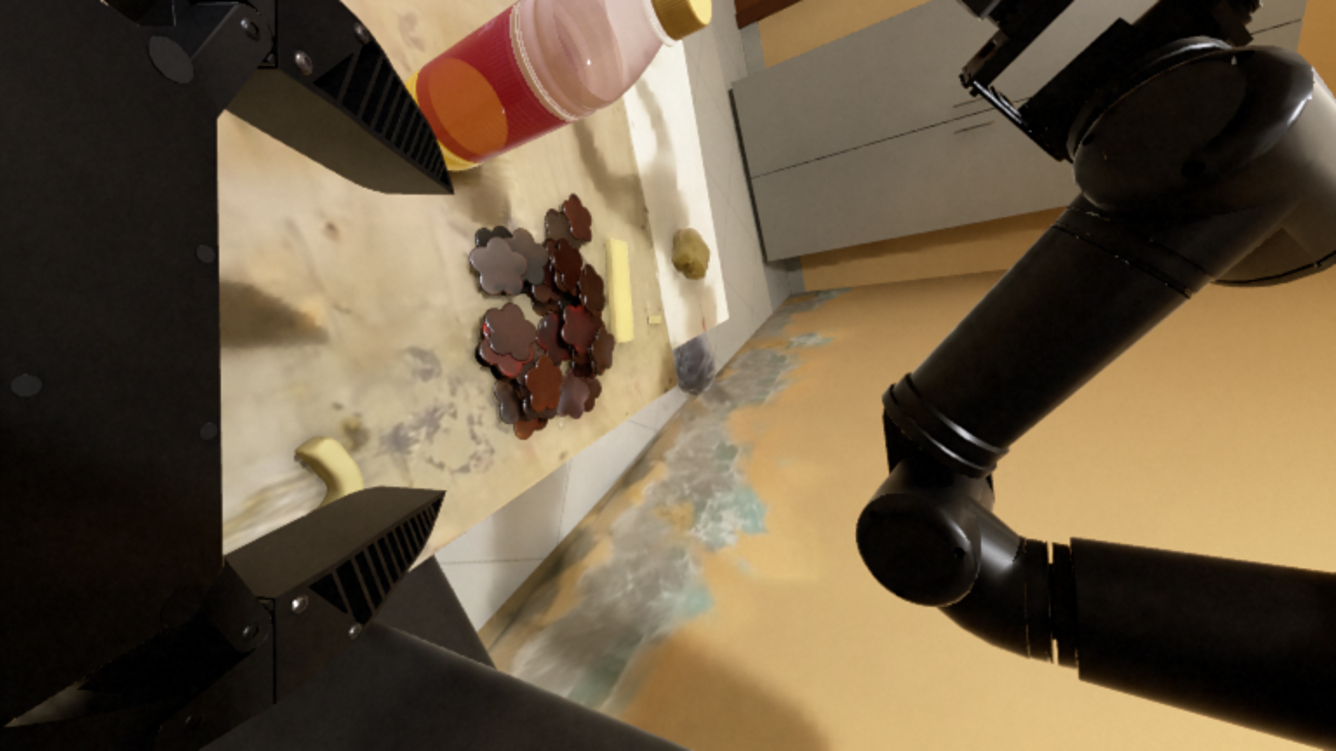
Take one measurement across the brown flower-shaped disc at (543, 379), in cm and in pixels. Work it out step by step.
Physical size ≈ 4.0 cm
Edges: (537, 358), (552, 409)
Size in pixels = √((552 - 537)² + (409 - 358)²) = 53 px
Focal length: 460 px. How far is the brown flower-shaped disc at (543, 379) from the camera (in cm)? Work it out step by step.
Depth = focal length · physical size / size in pixels = 460 · 4.0 / 53 = 34.7 cm
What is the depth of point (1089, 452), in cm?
104.1
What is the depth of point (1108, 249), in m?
0.233
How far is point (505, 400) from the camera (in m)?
0.314
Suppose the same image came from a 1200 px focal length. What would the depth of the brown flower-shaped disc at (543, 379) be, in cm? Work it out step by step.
Depth = focal length · physical size / size in pixels = 1200 · 4.0 / 53 = 90.6 cm
